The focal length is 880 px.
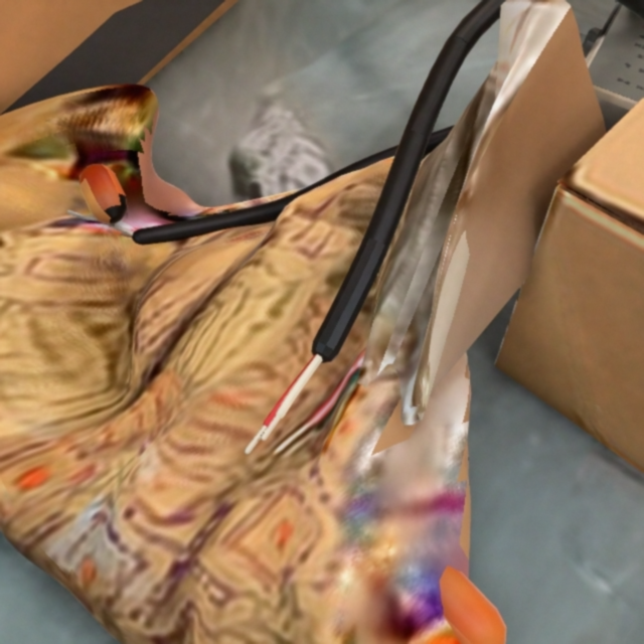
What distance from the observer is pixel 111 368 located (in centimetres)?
30.0

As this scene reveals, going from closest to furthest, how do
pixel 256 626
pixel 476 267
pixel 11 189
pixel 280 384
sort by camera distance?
pixel 256 626 → pixel 476 267 → pixel 280 384 → pixel 11 189

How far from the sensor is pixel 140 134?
0.336 m

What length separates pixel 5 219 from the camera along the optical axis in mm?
310

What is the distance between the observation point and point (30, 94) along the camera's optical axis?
32.9 centimetres

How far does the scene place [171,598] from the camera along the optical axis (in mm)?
236

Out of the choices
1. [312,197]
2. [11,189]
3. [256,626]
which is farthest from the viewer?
[11,189]

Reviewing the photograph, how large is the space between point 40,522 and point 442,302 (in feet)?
0.431

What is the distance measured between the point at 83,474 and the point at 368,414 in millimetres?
90

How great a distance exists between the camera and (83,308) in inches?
11.86

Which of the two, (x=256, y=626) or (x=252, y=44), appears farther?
(x=252, y=44)

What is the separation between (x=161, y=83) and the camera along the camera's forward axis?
40.0 centimetres

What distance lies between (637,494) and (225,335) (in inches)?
6.01

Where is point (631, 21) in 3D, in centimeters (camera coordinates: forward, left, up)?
(38.0, -13.4, 13.0)

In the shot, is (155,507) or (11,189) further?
(11,189)

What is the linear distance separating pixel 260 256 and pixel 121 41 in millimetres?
140

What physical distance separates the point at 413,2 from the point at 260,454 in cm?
27.8

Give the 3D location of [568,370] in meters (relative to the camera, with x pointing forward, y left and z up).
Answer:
(0.297, -0.083, -0.016)

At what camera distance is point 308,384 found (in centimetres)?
26.6

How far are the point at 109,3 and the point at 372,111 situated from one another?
0.402 ft

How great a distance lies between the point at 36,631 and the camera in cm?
26.9

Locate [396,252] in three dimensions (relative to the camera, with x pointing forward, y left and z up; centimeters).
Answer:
(27.5, -2.3, 2.2)

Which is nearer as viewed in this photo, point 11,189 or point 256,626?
point 256,626
